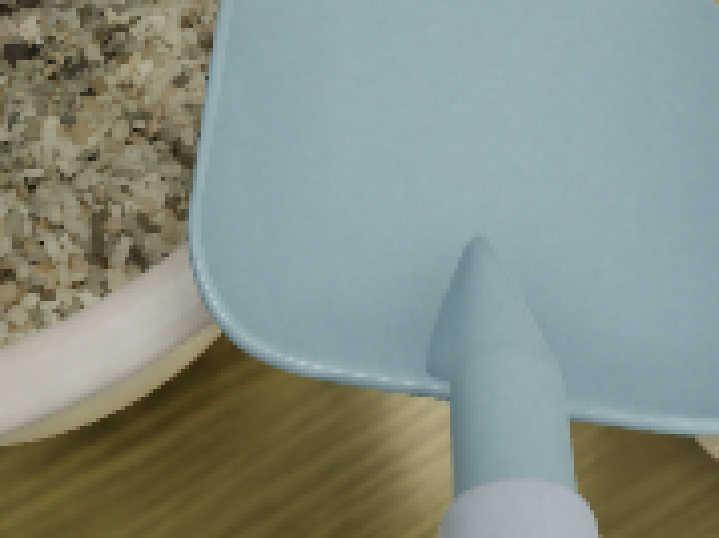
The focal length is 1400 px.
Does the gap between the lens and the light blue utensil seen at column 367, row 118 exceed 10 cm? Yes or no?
yes
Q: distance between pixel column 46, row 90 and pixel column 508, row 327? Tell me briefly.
About 15.1 cm, straight-line.
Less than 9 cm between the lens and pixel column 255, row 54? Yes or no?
no
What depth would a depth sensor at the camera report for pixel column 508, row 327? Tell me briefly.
14.7 cm or so.
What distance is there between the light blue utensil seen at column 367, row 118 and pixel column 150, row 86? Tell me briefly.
roughly 10.0 cm
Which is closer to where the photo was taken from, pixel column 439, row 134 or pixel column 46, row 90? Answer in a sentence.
Pixel column 439, row 134 is closer to the camera.
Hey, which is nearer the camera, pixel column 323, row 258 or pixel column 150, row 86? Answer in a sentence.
The closer one is pixel column 323, row 258.
